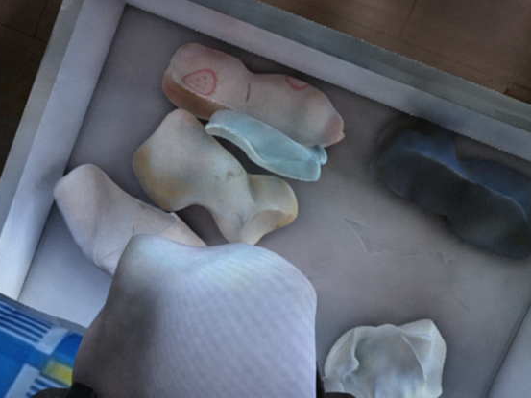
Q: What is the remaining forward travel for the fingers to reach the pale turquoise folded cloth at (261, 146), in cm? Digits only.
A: 24.2
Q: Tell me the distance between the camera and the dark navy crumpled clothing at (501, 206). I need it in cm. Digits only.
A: 37.2
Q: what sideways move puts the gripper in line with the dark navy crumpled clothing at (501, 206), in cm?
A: right 19.6
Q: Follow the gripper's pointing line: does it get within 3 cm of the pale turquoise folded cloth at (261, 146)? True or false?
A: false
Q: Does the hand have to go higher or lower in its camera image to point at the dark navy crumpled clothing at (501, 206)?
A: up
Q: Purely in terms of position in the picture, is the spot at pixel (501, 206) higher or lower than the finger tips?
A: higher
